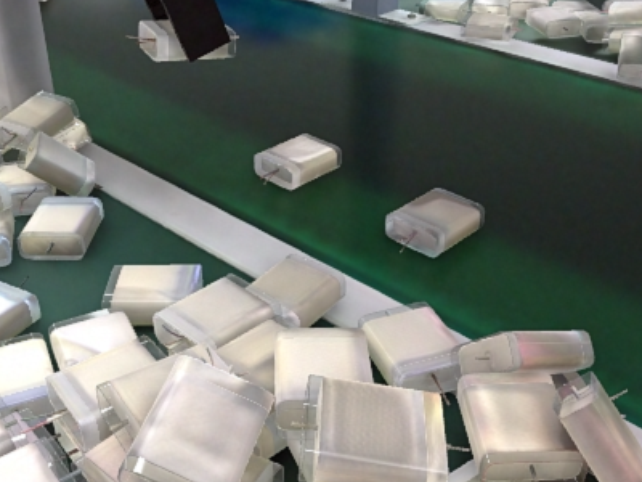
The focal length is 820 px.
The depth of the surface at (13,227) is 53.2 cm.
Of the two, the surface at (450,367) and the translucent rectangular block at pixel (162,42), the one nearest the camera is the surface at (450,367).
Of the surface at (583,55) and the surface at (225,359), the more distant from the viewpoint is the surface at (583,55).
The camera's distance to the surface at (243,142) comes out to 65.8 cm.
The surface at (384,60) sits 82.2 cm from the camera.
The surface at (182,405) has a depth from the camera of 30.4 cm.
